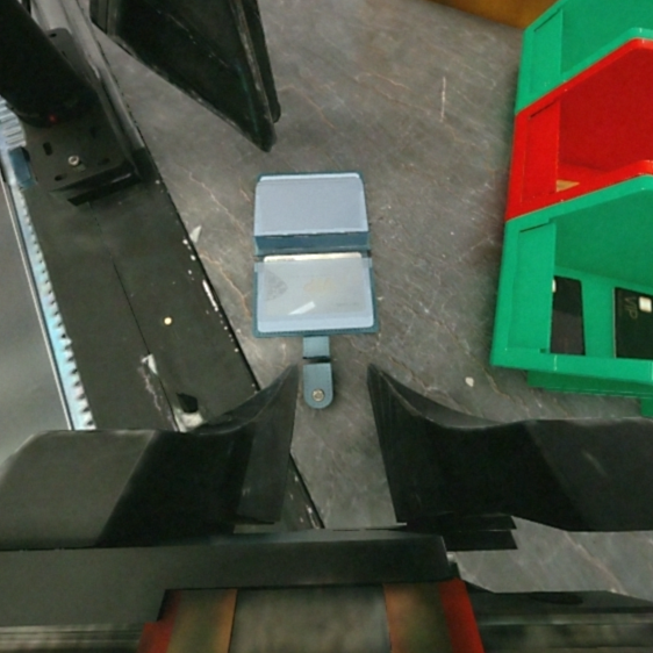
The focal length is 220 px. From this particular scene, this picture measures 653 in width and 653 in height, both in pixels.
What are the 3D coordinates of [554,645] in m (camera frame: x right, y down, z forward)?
(0.024, 0.034, 0.022)

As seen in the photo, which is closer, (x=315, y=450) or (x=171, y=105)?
(x=315, y=450)

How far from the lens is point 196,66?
0.417 ft

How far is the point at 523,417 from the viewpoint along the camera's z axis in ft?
0.546

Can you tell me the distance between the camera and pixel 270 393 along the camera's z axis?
9.5 centimetres

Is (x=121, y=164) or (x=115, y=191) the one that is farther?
(x=115, y=191)

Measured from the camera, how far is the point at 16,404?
6.79 inches

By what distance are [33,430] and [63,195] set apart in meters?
0.191

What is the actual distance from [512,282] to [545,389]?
9.2cm

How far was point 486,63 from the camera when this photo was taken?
0.260 meters

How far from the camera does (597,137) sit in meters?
0.195

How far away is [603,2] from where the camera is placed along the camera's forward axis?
200 mm

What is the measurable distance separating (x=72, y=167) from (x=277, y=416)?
0.281 metres

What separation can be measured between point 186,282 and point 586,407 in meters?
0.345

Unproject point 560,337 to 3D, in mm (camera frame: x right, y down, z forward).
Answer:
(196, 10, 176)

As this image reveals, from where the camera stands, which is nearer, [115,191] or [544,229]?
[544,229]

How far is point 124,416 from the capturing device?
0.170 meters
